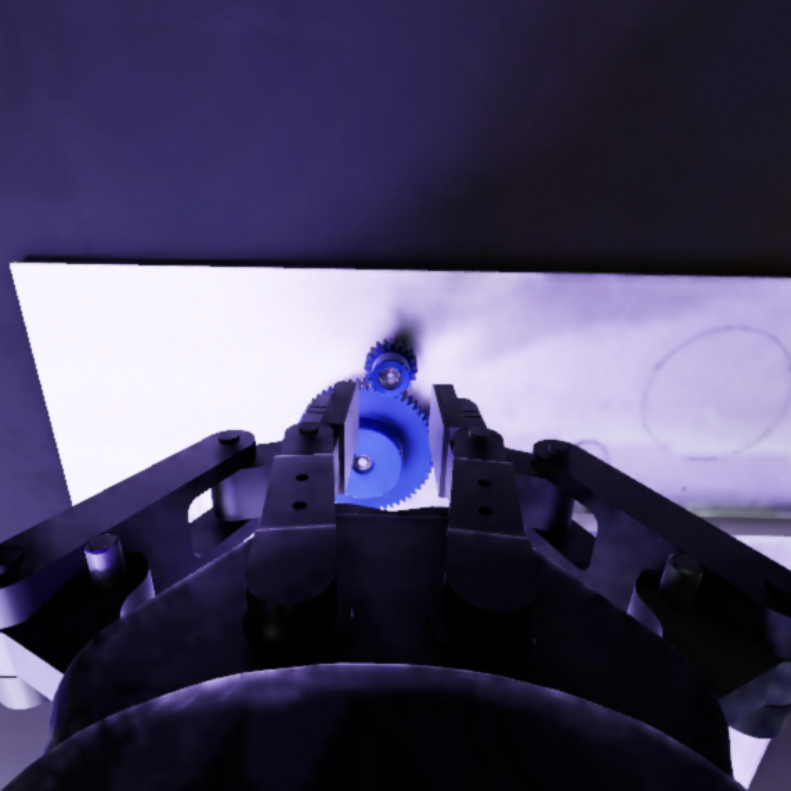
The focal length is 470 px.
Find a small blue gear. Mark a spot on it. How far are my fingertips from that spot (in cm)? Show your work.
Where the fingertips would meet: at (394, 417), depth ≈ 15.7 cm
Small blue gear: at (398, 357), depth ≈ 18.3 cm
Forward = object depth − fingertip depth = 18.3 − 15.7 = 2.6 cm
Right of the fingertips ≈ 0.2 cm
Down from the fingertips ≈ -2.2 cm
Distance = √(forward² + right² + down²) = √(2.6² + 0.2² + (-2.2)²) = 3.4 cm
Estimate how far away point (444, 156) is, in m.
0.18
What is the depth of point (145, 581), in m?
0.08
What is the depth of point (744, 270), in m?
0.19
